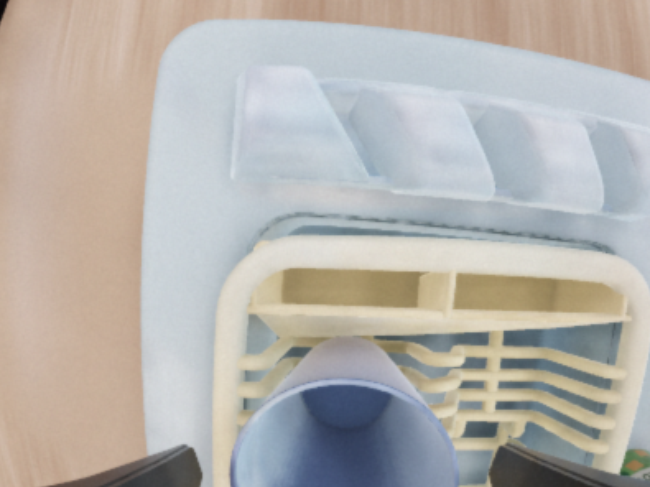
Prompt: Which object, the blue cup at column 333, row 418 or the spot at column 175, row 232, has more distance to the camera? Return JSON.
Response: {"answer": "blue cup at column 333, row 418"}

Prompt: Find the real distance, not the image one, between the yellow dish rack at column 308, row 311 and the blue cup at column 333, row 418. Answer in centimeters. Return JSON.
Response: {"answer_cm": 5.5}

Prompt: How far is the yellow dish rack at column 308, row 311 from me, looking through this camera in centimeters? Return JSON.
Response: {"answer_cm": 12.5}

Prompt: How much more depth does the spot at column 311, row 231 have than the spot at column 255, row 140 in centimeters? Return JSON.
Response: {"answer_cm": 7.1}

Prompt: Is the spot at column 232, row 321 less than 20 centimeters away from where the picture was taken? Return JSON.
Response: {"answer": true}

